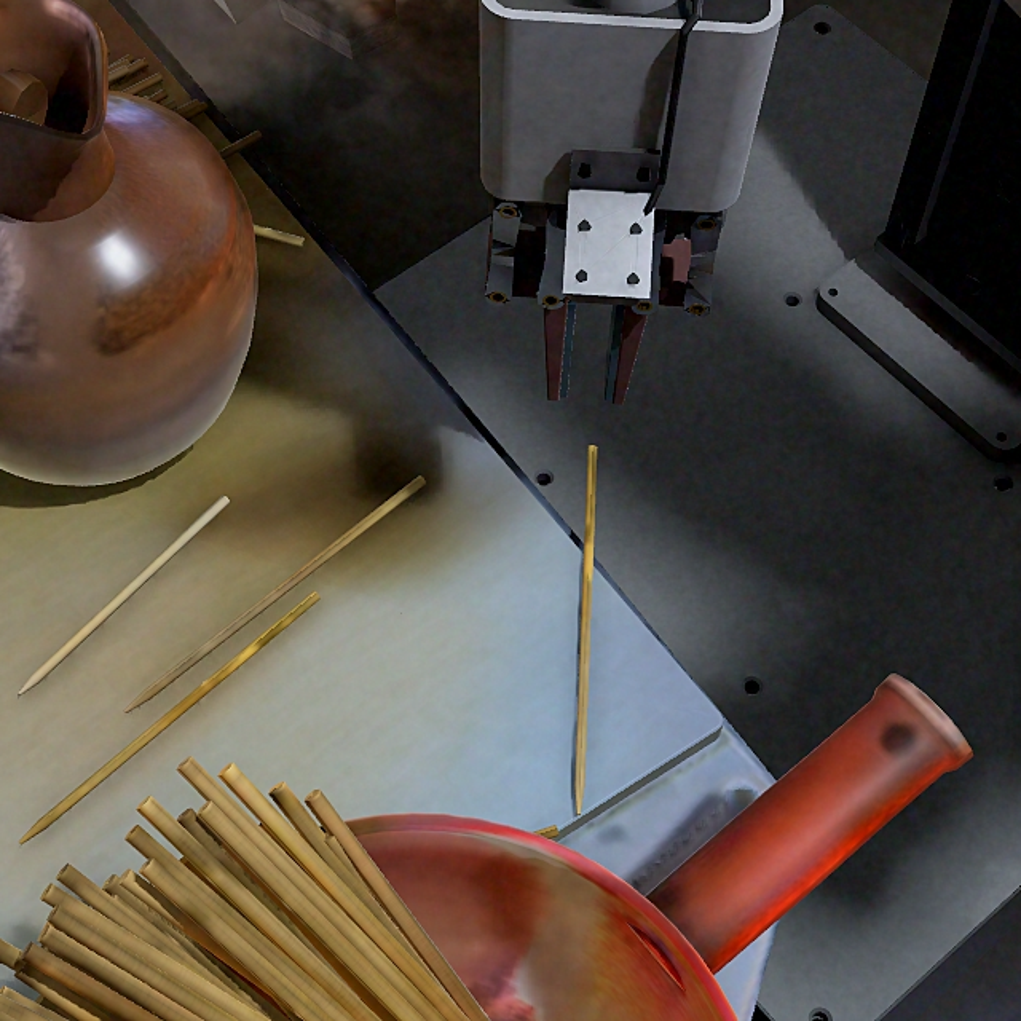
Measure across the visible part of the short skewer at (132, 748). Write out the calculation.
Actual size ≈ 14.1 cm
Edges: (19, 843), (317, 594)
Size in pixels = √((317 − 19)² + (843 − 594)²) = 388 px
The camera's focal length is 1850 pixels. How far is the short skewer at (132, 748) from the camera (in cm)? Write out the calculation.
Distance = focal length × actual size ÷ size in pixels = 1850 × 14.1 ÷ 388 = 67.2 cm
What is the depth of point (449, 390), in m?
0.772
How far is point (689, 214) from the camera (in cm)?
60.6
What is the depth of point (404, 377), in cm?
76.2
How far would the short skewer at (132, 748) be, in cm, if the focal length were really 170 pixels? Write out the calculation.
Distance = focal length × actual size ÷ size in pixels = 170 × 14.1 ÷ 388 = 6.2 cm
